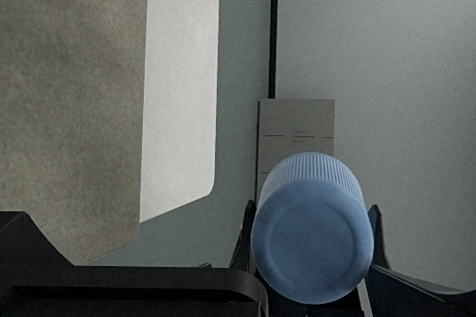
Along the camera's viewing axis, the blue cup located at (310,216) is 146 mm out.
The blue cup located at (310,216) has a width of 55 mm.
